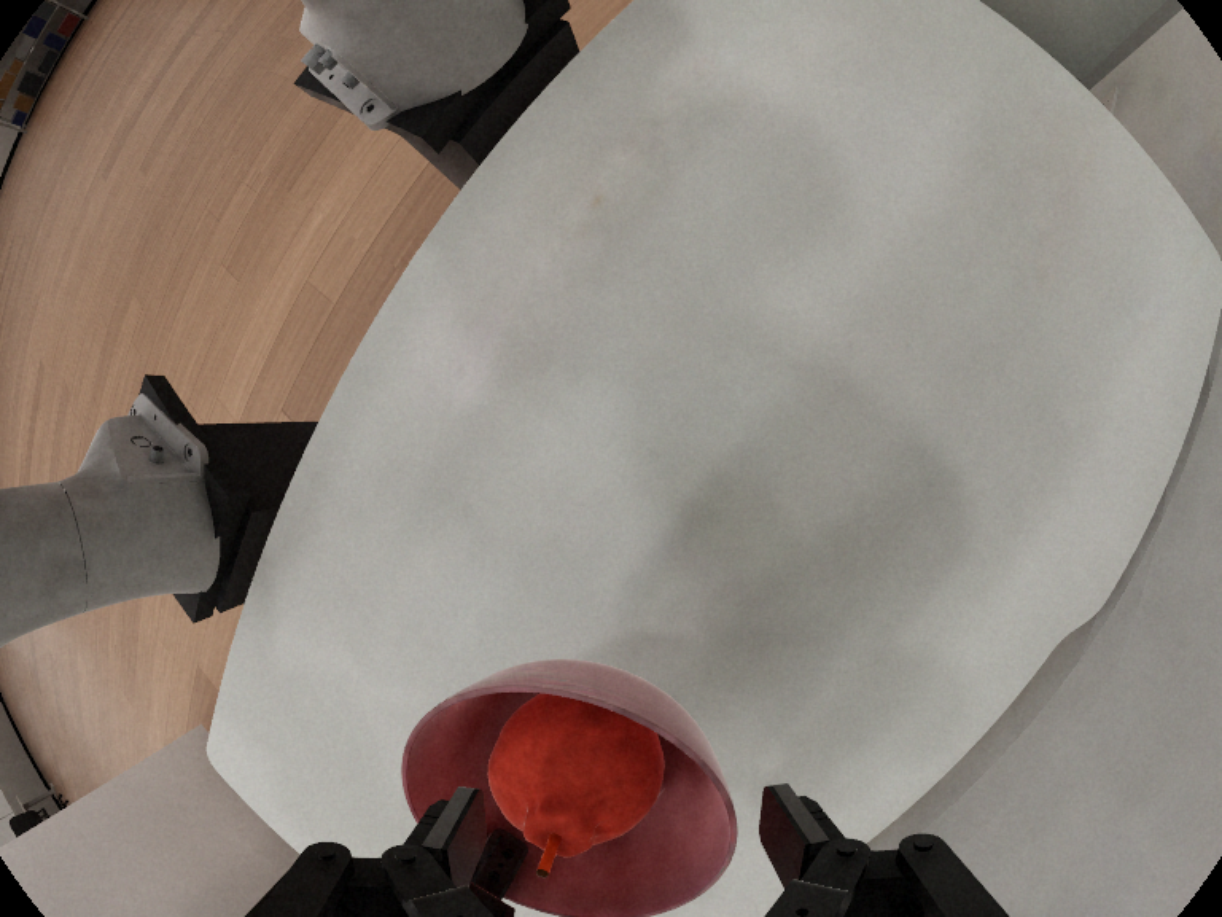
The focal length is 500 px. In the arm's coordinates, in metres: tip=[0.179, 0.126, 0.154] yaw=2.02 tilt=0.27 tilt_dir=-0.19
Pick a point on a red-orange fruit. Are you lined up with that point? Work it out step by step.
Red-orange fruit: pixel (564, 764)
Where the gripper would land: (648, 690)
Offset right in the picture ≈ -0.031 m
Offset up in the picture ≈ -0.021 m
Picture right, in the arm's axes = (cos(yaw), sin(yaw)) = (cos(2.02), sin(2.02)) = (-0.434, 0.901)
Picture up, in the arm's axes = (-sin(yaw), cos(yaw)) = (-0.901, -0.434)
Move = offset right * picture right + offset up * picture up = -0.031 * (-0.434, 0.901) + (-0.021) * (-0.901, -0.434) = (0.032, -0.019) m
Target = tip + move = (0.179, 0.126) + (0.032, -0.019) = (0.211, 0.107) m
Length of the move = sqrt(0.032^2 + (-0.019)^2) = 0.037 m
Lined up (within 0.02 m)? 0.037 >= 0.02, so no
